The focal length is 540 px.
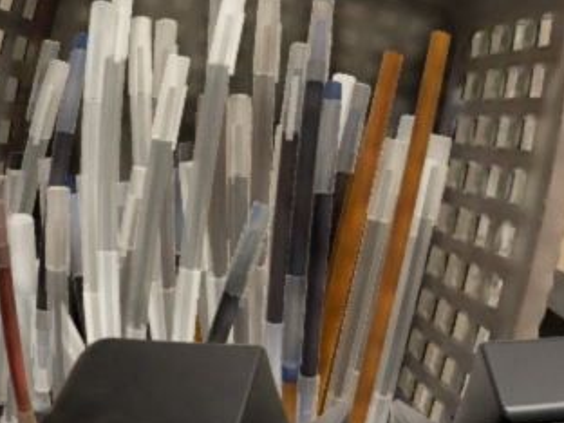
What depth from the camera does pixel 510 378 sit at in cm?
4.3

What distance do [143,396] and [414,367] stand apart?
0.17 meters

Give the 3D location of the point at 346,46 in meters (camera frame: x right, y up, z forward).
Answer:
(0.024, 0.064, 0.202)

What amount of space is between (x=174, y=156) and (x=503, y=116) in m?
0.12

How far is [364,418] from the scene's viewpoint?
0.20 meters

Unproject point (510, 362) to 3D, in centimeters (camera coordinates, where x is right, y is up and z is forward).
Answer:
(2.1, -1.4, 4.5)

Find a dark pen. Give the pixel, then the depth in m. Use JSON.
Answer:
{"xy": [310, 102], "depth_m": 0.187}

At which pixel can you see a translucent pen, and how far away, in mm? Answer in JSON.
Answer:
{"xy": [192, 279], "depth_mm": 189}

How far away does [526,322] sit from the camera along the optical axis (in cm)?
14.0

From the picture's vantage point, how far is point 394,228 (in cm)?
19.5

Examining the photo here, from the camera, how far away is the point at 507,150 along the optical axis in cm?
15.8

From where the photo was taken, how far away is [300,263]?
0.619 feet

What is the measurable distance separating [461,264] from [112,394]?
0.15 m

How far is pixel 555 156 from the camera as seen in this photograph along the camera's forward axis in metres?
0.13

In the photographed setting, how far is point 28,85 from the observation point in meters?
0.20

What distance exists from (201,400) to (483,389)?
0.085 ft
